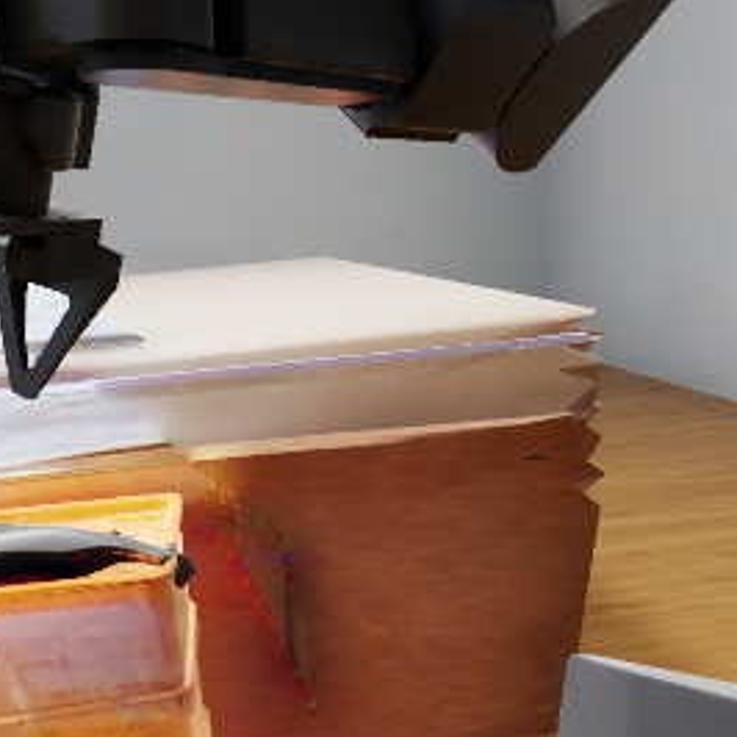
Find the distance between the spot at column 45, row 217 and the camera.
A. 33.6 cm B. 23.8 cm C. 16.9 cm D. 12.0 cm
=> A
Find the distance between the spot at column 18, row 123 and the camera.
A. 21.5 cm B. 30.6 cm
=> B
Find the distance between the spot at column 699, row 699 and the camera.
A. 7.3 cm B. 19.8 cm C. 12.0 cm
=> A
Find the distance between the spot at column 574, row 699 and the camera.
A. 18.3 cm B. 9.7 cm
=> B
Find the distance between the spot at column 98, row 594 and the camera.
A. 31.2 cm B. 7.5 cm C. 15.4 cm D. 63.5 cm
=> D
